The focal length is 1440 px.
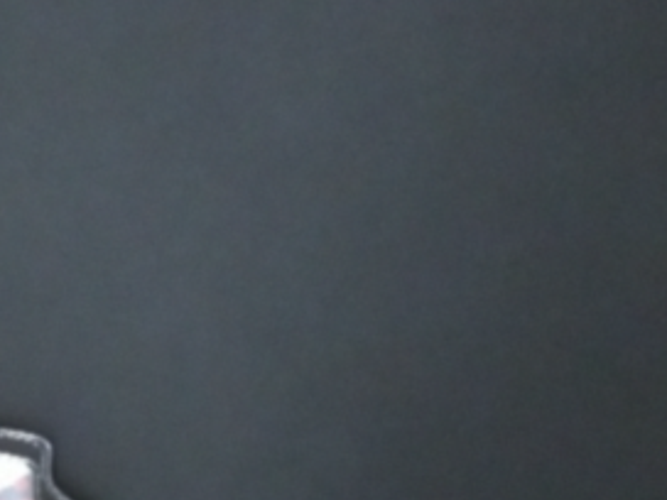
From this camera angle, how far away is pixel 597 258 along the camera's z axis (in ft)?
1.604

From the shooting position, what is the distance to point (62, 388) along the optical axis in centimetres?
51.8

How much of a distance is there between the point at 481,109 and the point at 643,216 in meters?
0.067

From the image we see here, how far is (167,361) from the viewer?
512 millimetres

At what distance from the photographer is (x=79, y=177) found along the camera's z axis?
0.488 meters

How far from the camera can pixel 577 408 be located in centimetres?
51.0

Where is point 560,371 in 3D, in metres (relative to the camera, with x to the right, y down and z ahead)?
(0.080, 0.043, 0.505)

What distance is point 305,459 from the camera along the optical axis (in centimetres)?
52.4

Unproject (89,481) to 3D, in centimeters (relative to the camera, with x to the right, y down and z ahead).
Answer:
(-8.8, 8.4, 53.2)

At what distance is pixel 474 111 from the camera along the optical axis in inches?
18.57

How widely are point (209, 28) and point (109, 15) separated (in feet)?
0.106

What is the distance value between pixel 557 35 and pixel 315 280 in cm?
11.7

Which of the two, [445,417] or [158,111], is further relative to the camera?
[445,417]

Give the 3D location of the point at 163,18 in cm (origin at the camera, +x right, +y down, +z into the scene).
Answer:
(-5.4, -7.4, 46.6)

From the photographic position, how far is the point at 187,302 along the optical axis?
0.503m

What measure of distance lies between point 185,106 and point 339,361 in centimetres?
10.5

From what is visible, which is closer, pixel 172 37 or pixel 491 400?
pixel 172 37

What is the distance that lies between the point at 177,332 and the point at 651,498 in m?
0.182

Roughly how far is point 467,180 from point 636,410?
0.349 feet

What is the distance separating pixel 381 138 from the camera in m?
0.477
